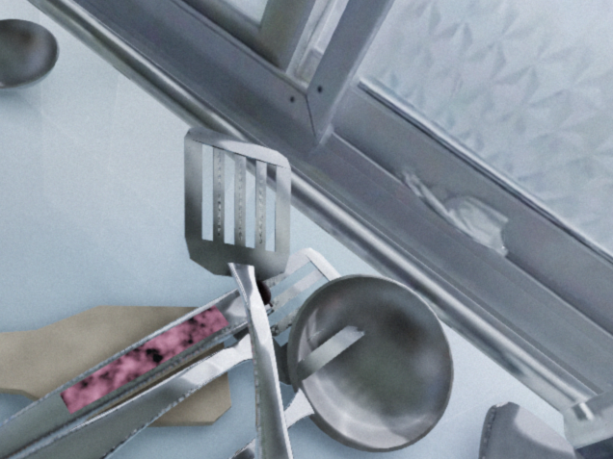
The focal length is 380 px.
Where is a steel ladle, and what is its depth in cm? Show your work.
Pixel: (365, 408)
Edge pixels: (366, 451), (374, 274)
Size in pixels = √((374 − 366)² + (451 − 274)²) = 177 px
Actual size ≈ 10.7 cm
Depth = focal length × actual size ÷ size in pixels = 380 × 10.7 ÷ 177 = 23.0 cm
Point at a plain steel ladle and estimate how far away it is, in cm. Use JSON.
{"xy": [7, 47], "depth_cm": 32.8}
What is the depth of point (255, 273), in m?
0.230
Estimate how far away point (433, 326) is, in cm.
24.8
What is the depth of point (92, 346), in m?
0.197
